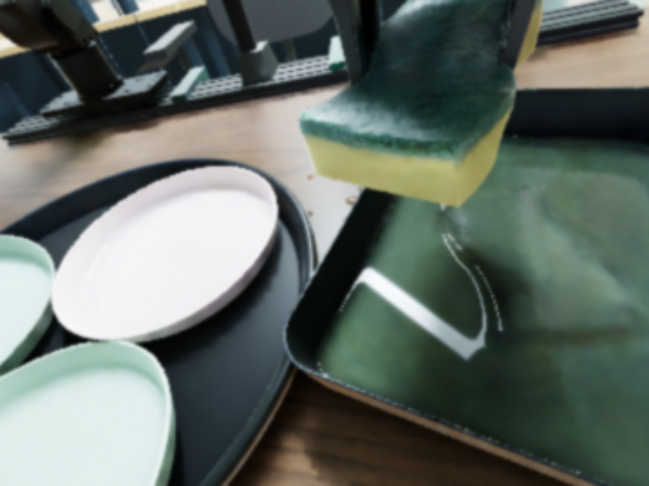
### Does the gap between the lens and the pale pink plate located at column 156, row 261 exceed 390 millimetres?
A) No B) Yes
A

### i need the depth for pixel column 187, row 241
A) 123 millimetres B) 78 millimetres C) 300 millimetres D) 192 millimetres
C

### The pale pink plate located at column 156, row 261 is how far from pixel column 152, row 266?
6 millimetres

